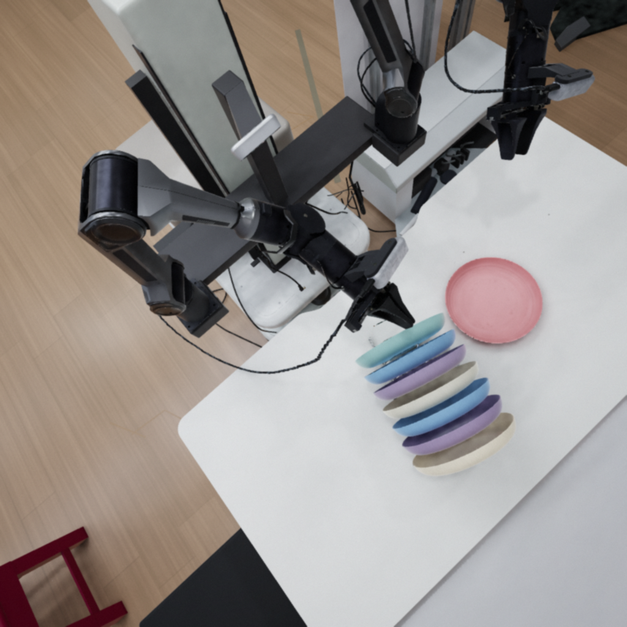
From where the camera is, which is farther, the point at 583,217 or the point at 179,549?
the point at 179,549

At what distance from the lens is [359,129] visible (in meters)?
0.953

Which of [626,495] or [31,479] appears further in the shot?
[31,479]

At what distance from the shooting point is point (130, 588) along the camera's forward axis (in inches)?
60.57

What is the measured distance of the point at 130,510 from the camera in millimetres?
1631

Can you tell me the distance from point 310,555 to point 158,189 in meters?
0.735

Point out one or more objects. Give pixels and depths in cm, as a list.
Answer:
- green plate [414, 333]: 70.5 cm
- blue plate [392, 370]: 70.7 cm
- red stool [9, 586]: 126.7 cm
- purple plate [423, 373]: 67.9 cm
- pink plate [472, 295]: 90.3 cm

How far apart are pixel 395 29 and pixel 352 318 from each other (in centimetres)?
51.9

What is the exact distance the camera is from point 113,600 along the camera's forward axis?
1.536 meters

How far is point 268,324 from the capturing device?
1298mm

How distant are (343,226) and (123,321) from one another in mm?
1201

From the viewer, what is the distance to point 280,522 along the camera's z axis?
828mm

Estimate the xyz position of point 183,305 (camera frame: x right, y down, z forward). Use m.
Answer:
(-0.238, -0.015, 0.726)

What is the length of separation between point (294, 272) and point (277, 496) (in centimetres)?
72.3

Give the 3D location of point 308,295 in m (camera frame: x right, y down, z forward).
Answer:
(-0.015, -0.059, 1.304)

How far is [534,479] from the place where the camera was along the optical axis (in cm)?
77.5

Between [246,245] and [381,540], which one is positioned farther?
[246,245]

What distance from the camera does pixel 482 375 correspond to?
0.849 meters
